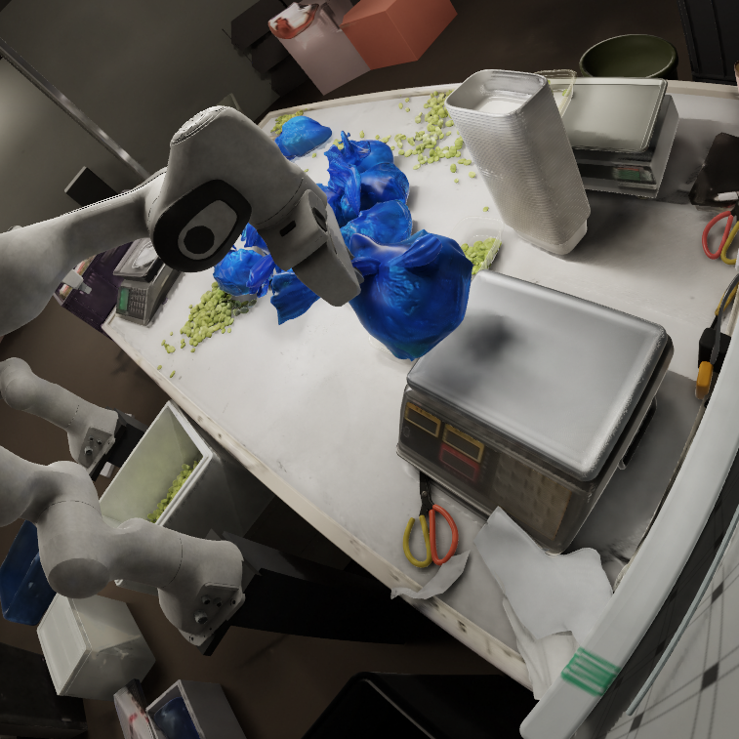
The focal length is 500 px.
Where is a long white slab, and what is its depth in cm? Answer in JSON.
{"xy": [705, 453], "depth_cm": 35.9}
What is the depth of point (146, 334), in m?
1.633
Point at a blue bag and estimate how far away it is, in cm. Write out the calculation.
Pixel: (397, 275)
Endpoints: (408, 359), (412, 235)
Apparent size = √((412 - 408)² + (359 - 235)²) = 124 px
Physical size ≈ 16.9 cm
Distance = focal length × physical size / apparent size = 500 × 16.9 / 124 = 68.1 cm
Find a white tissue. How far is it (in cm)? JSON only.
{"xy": [456, 562], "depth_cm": 67.4}
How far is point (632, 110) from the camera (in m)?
0.716
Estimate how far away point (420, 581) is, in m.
0.697
